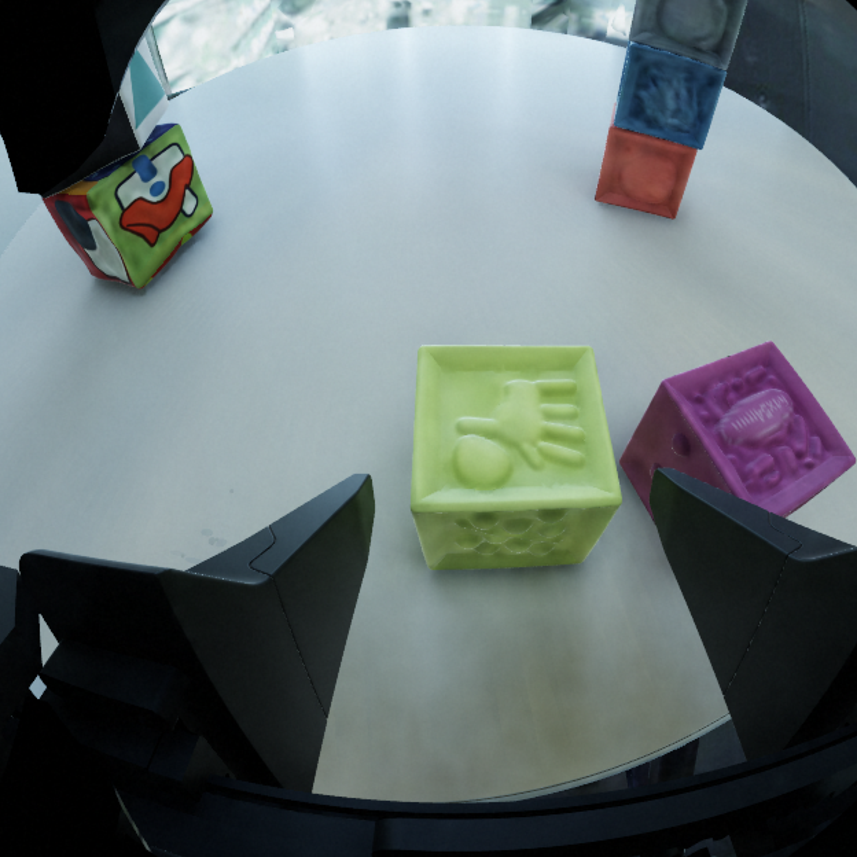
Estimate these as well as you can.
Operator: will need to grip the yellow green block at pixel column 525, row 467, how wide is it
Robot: 5.2 centimeters.
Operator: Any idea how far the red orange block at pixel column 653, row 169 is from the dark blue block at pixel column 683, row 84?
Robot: 6.1 centimeters.
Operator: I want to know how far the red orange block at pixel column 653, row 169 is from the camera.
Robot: 24.8 centimeters.
